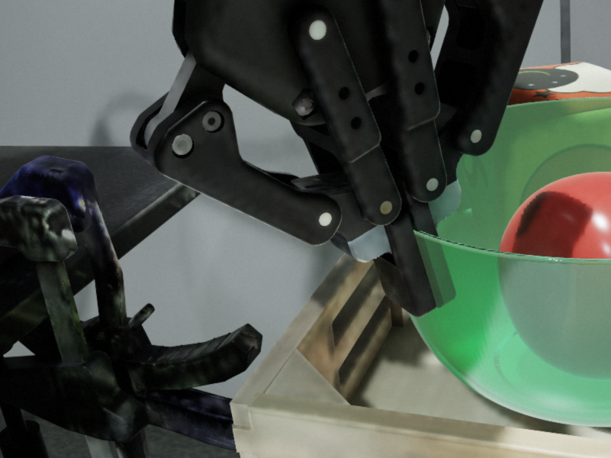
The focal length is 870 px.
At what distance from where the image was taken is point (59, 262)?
40.8 centimetres

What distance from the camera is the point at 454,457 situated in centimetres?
24.4

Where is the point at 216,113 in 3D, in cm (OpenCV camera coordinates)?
(-2.3, -2.9, 22.0)

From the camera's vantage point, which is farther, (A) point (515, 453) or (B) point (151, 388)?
(B) point (151, 388)

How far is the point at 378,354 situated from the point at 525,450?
0.471 ft

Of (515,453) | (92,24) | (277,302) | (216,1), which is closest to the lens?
(216,1)

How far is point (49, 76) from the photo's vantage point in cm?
145.2

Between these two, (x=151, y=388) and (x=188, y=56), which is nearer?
(x=188, y=56)

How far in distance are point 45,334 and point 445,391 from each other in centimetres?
23.2

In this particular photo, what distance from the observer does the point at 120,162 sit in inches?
23.48

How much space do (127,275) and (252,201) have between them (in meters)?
1.385

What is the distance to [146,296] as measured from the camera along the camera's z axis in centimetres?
158.4

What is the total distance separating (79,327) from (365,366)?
5.88 inches

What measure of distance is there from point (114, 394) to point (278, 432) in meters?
0.197

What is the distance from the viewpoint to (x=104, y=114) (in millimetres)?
1443

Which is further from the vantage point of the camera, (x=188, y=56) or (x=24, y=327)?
(x=24, y=327)

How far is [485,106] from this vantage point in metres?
0.255

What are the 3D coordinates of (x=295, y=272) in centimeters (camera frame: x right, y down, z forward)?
(-1.7, 7.2, 143.9)

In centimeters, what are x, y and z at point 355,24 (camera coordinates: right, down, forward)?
(1.3, -5.4, 23.1)

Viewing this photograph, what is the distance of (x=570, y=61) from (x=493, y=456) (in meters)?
0.989

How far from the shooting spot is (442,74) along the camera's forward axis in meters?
0.272

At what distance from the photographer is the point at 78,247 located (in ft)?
1.529

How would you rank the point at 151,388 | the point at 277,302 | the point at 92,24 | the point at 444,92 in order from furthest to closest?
1. the point at 277,302
2. the point at 92,24
3. the point at 151,388
4. the point at 444,92
